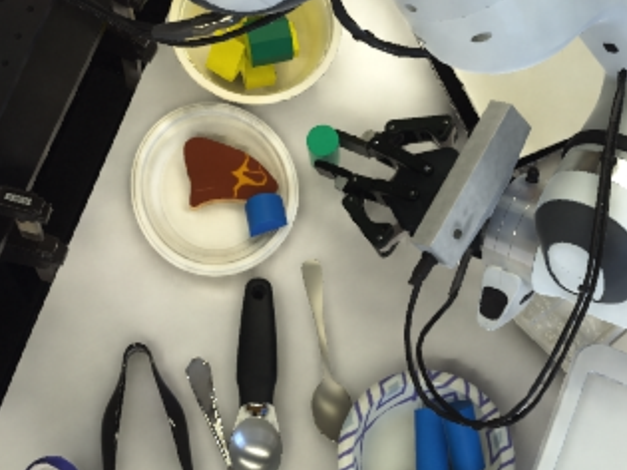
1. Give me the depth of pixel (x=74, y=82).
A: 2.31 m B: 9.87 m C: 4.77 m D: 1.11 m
D
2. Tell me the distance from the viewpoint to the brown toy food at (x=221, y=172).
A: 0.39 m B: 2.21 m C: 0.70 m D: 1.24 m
D
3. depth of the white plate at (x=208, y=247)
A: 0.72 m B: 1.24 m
B
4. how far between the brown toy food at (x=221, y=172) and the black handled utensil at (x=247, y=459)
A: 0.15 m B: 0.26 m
B
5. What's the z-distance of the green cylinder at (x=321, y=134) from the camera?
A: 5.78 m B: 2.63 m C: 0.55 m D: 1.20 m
D
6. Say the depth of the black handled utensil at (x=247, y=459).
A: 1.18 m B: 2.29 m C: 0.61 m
A
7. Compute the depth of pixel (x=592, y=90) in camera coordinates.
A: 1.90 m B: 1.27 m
B
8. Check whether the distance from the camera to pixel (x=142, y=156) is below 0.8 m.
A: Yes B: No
B
